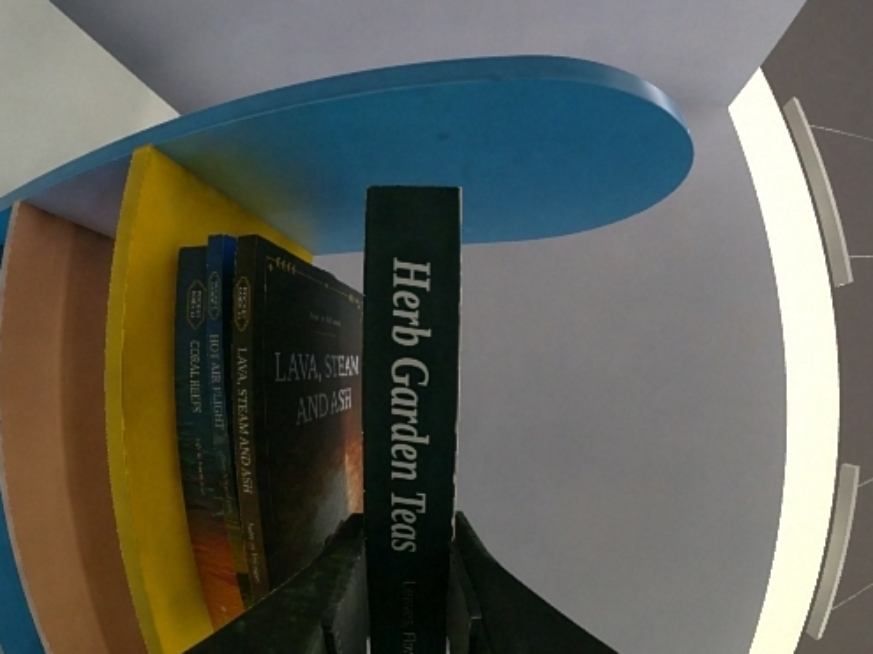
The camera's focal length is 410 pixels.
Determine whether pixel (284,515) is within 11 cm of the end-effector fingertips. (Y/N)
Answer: Y
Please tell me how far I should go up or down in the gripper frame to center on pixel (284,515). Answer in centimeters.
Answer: down by 1 cm
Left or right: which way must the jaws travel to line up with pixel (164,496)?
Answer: left
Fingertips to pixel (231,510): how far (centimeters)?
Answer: 9 cm
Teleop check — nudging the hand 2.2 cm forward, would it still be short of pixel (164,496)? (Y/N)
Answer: Y
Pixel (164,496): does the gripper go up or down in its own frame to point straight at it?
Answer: down
